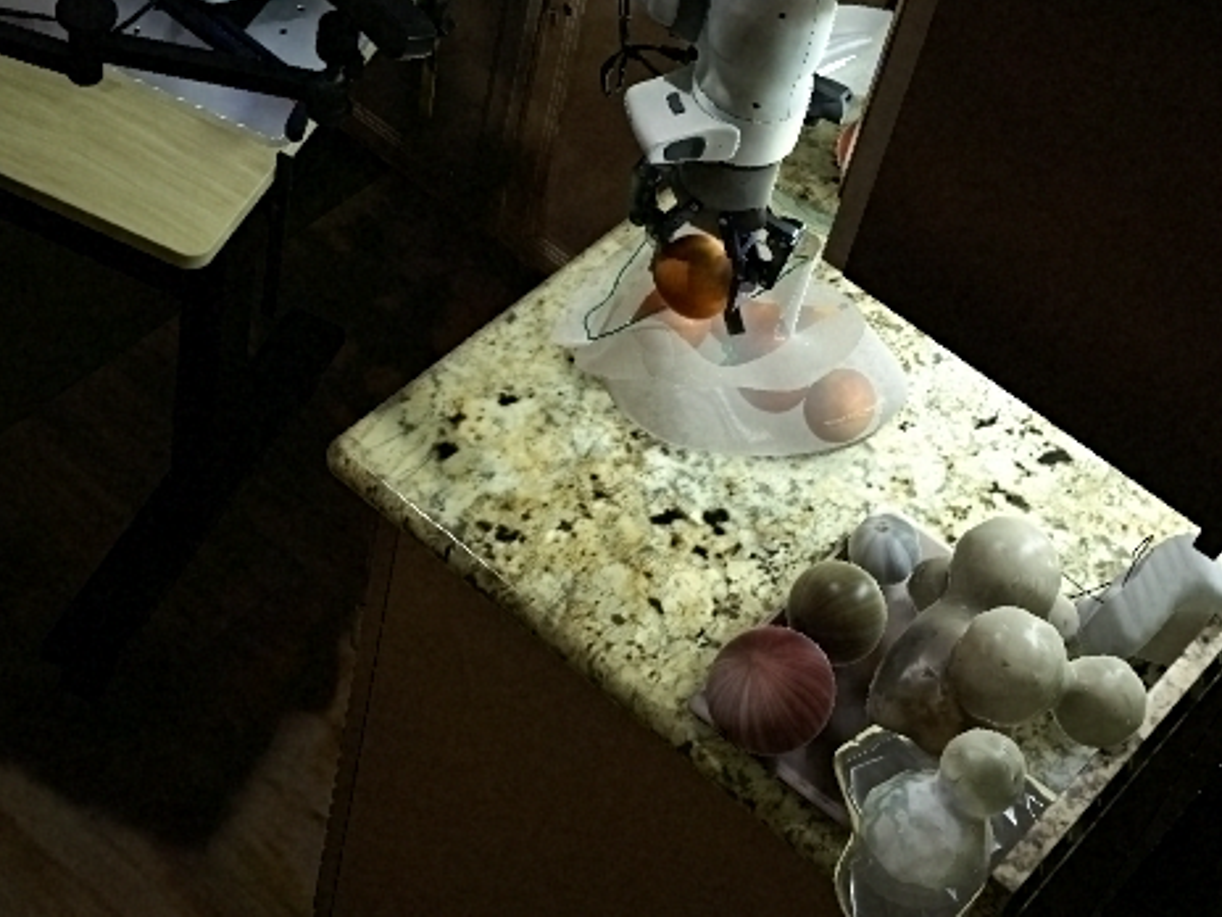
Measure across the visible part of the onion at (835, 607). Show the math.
True size ~ 8.0 cm
Edge pixels: (798, 574), (876, 643)
Apparent size = sqrt((876 - 798)**2 + (643 - 574)**2) = 104 px
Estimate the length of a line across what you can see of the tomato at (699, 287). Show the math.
True size ~ 6.7 cm
Edge pixels: (675, 239), (713, 315)
Apparent size = sqrt((713 - 675)**2 + (315 - 239)**2) = 85 px
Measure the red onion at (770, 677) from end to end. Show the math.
True size ~ 9.6 cm
Edge pixels: (770, 627), (770, 756)
Apparent size = 756 - 627 = 129 px
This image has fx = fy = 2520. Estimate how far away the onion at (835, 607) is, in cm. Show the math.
Distance = focal length * true size / apparent size = 2520 * 8.0 / 104 = 193.8 cm
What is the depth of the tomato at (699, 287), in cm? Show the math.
Distance = focal length * true size / apparent size = 2520 * 6.7 / 85 = 198.6 cm
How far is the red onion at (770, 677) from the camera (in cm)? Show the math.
Distance = focal length * true size / apparent size = 2520 * 9.6 / 129 = 187.5 cm
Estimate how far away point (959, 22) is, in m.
1.427
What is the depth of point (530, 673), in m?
2.087
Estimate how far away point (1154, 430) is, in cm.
149.8
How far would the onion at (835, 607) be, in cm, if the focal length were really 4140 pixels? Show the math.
Distance = focal length * true size / apparent size = 4140 * 8.0 / 104 = 318.5 cm
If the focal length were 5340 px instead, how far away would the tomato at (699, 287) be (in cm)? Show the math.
Distance = focal length * true size / apparent size = 5340 * 6.7 / 85 = 420.9 cm
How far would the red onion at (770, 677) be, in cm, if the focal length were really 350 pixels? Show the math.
Distance = focal length * true size / apparent size = 350 * 9.6 / 129 = 26.0 cm
